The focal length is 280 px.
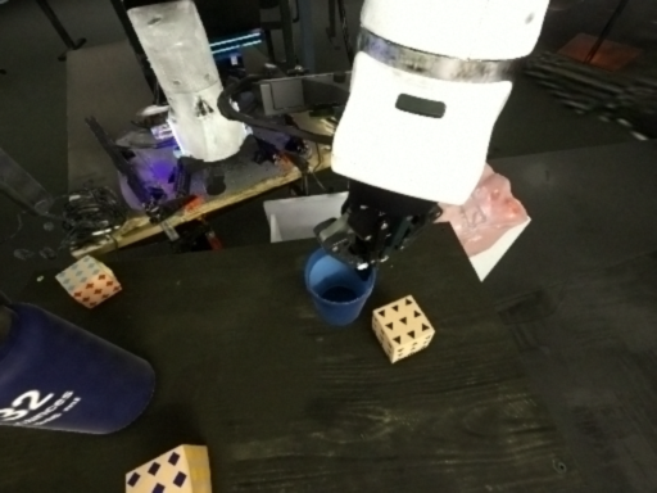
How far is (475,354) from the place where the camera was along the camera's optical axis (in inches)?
15.17

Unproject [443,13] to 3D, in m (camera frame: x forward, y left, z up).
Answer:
(0.111, -0.046, 0.092)

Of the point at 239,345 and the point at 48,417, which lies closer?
the point at 48,417

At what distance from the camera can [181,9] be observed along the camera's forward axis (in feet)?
1.548

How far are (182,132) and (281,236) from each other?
1.024 ft

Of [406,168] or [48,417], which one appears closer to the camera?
[406,168]

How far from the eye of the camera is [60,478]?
1.046ft

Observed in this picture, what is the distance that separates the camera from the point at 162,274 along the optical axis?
1.580ft

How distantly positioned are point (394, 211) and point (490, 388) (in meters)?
0.311

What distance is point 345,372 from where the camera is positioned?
0.377 m

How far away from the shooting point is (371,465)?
317mm

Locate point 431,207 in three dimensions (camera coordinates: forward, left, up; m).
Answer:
(0.203, -0.075, 0.028)

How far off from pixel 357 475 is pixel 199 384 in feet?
0.740

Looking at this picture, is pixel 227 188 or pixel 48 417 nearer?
pixel 48 417

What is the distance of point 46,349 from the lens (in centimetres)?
23.3

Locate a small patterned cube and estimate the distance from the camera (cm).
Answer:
(75, 280), 41.9 cm

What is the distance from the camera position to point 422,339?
0.349 m
